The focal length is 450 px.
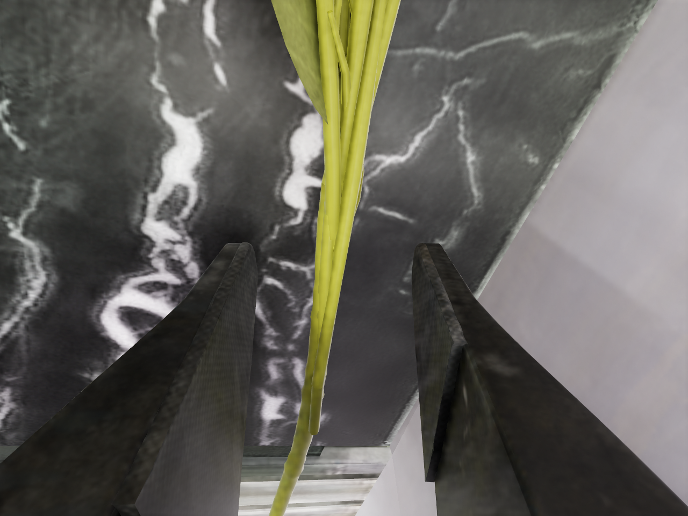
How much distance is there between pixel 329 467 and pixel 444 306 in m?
0.187

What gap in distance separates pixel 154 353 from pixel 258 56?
7.6 centimetres

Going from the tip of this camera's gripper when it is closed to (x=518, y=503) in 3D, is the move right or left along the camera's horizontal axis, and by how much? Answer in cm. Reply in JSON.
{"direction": "right", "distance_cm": 2.7}

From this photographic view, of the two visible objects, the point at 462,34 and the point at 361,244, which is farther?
the point at 361,244

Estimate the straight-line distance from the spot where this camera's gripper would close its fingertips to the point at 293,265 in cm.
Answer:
3.3

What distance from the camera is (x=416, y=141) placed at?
134 millimetres

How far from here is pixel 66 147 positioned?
11.6 cm

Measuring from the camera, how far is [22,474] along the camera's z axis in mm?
60

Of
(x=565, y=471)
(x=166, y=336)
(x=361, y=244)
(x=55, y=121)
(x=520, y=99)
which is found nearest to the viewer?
(x=565, y=471)

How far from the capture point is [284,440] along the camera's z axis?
212 mm

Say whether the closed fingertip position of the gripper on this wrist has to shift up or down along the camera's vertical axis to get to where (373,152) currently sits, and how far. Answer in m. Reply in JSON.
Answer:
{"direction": "up", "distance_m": 0.039}

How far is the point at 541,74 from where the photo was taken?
0.426 feet

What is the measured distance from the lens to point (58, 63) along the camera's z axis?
4.13 inches

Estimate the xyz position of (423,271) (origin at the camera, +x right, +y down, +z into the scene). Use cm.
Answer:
(1.9, 0.3, 10.6)

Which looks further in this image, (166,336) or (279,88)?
(279,88)

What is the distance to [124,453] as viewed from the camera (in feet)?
0.206

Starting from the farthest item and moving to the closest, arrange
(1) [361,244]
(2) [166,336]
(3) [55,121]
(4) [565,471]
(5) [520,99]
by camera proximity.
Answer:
(1) [361,244] → (5) [520,99] → (3) [55,121] → (2) [166,336] → (4) [565,471]

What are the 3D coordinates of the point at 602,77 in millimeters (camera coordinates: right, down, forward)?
(77, -54, 134)

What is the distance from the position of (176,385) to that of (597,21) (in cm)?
13.9

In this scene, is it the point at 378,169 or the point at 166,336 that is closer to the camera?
the point at 166,336

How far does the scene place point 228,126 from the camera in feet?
0.397

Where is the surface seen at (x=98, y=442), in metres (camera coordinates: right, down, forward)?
(-0.035, 0.026, 0.064)

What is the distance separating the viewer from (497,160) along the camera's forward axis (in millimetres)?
144

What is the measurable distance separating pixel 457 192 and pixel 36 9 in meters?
0.120

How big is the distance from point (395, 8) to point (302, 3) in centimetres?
1.4

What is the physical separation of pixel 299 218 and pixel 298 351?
61mm

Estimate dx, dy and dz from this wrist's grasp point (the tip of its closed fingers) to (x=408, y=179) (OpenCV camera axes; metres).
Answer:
(0.023, -0.033, 0.018)
